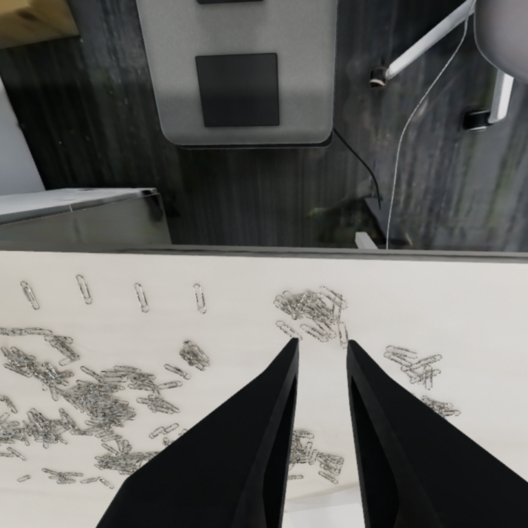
<question>Give the along-axis distance from the fingertip plane to pixel 142,376.
(A) 41 mm (B) 79 mm</question>
<answer>B</answer>
<question>Quick one: lateral offset from the jaws to pixel 10,330?
(A) 291 mm to the right (B) 291 mm to the left</question>
<answer>B</answer>
<question>How far above or below the gripper's pointing line does pixel 180,350 sit in the in-hand camera?
(A) 82 mm up (B) 82 mm down</question>
<answer>B</answer>
<question>lateral delta fingertips to pixel 180,350
(A) 127 mm to the left (B) 127 mm to the right</question>
<answer>A</answer>
<question>Is the gripper going to be short of pixel 180,350 even after moving 59 mm in the direction it points?
(A) No (B) Yes</question>
<answer>B</answer>
<question>Looking at the image, how far left or right of the fingertips is pixel 142,376?
(A) 173 mm to the right (B) 173 mm to the left</question>
<answer>B</answer>
